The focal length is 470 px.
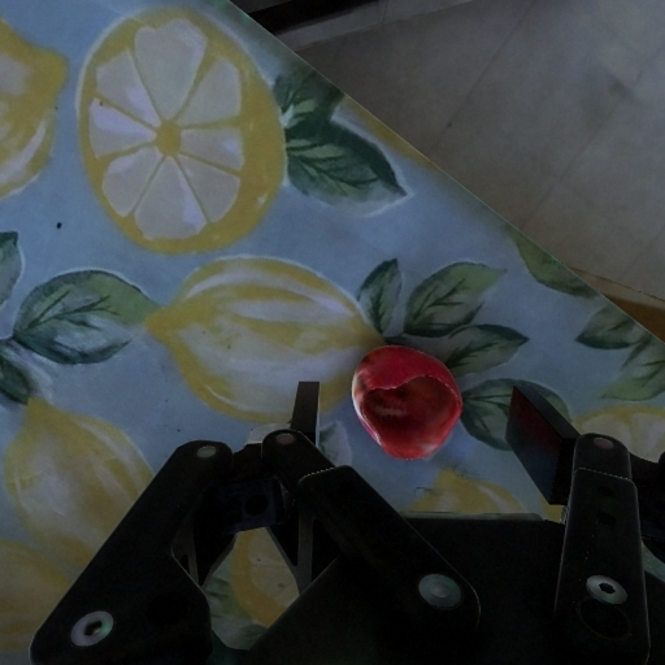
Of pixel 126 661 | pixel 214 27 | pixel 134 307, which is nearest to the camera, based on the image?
pixel 126 661

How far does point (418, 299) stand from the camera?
187 mm

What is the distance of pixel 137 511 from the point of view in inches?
3.59

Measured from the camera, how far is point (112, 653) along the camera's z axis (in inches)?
2.50

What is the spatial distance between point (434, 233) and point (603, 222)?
905 millimetres

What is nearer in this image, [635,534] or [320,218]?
[635,534]

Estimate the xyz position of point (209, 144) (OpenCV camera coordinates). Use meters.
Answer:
(-0.044, -0.067, 0.173)

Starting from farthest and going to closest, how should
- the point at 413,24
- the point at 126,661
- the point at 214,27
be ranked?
the point at 413,24
the point at 214,27
the point at 126,661

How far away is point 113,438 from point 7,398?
0.150 feet

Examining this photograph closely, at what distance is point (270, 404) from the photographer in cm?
20.0

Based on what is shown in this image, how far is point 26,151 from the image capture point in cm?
17.4

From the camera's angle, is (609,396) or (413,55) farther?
(413,55)

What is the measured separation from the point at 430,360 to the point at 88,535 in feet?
0.58

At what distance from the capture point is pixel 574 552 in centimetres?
7.7

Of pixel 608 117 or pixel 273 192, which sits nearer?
pixel 273 192

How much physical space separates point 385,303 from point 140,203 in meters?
0.10

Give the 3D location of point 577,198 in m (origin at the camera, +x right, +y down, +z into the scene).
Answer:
(0.471, -0.258, 0.908)

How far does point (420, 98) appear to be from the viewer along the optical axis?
2.839 ft

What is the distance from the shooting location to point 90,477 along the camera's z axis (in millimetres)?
212

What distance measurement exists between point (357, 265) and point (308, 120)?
54 millimetres

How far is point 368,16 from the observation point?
81.4 cm

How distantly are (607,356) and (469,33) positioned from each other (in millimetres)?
845

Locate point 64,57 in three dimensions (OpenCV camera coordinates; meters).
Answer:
(-0.091, -0.093, 0.166)
